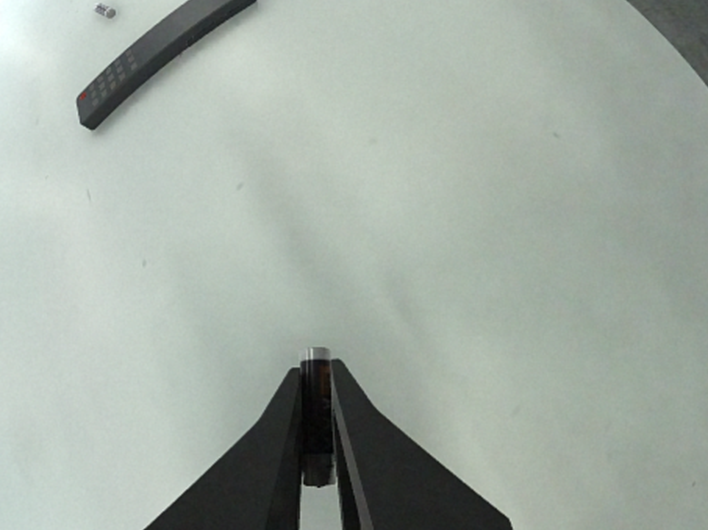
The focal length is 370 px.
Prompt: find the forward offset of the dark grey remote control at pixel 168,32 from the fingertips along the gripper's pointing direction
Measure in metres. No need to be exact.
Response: I'd say 0.18 metres.

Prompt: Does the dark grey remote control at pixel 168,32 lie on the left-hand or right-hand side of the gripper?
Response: Should be left.

